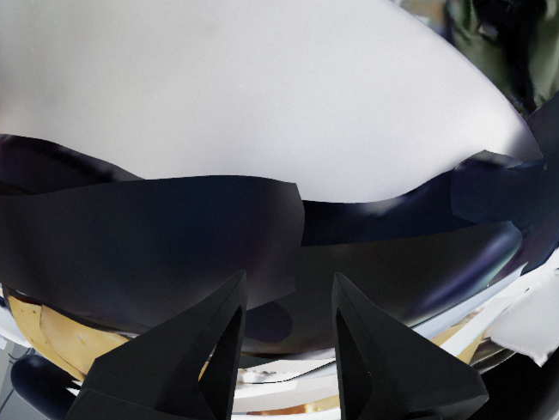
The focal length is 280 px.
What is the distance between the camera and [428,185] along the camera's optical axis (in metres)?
0.118

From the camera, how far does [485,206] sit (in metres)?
0.120

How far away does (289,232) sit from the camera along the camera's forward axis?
0.413 ft

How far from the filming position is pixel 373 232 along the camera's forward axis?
132 millimetres

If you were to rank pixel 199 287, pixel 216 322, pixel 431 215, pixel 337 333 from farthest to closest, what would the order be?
pixel 199 287
pixel 431 215
pixel 337 333
pixel 216 322

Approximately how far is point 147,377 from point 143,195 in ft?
0.297

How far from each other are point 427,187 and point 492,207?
0.148 ft

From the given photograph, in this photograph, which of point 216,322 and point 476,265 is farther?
point 476,265

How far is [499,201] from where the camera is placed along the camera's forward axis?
116 mm

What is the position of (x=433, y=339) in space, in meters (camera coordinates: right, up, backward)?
(0.135, -0.115, -0.203)

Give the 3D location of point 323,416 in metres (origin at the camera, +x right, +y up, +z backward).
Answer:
(0.032, -0.160, -0.174)

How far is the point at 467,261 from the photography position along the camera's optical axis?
0.137m

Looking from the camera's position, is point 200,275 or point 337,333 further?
point 200,275

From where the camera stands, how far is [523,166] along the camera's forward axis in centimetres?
10.2

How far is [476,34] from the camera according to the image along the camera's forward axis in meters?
0.558

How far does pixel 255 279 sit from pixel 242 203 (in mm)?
47

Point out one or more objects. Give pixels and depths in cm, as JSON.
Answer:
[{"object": "long white strip", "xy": [449, 317], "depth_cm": 12.3}]

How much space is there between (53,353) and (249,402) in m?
0.261
